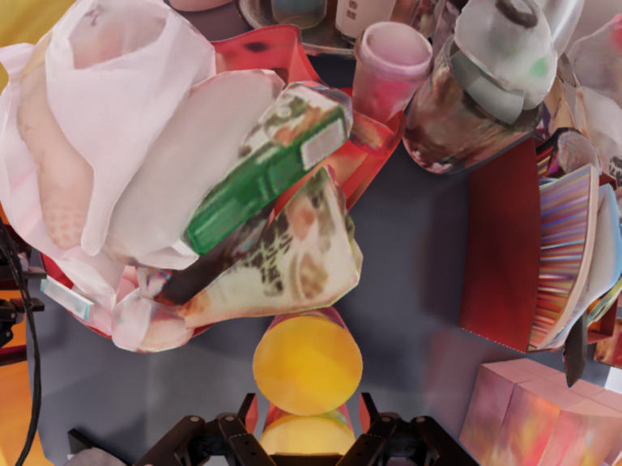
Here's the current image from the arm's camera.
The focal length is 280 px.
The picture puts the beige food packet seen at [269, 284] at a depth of 0.18 metres.
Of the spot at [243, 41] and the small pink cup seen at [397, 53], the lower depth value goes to the small pink cup seen at [397, 53].
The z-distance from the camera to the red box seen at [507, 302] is 0.18 metres.
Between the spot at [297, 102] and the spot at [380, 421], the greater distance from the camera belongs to the spot at [297, 102].
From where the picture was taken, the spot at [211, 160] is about 0.16 metres away.
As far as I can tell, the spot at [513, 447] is 0.15 metres from the camera.
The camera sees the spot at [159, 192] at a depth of 0.16 metres.
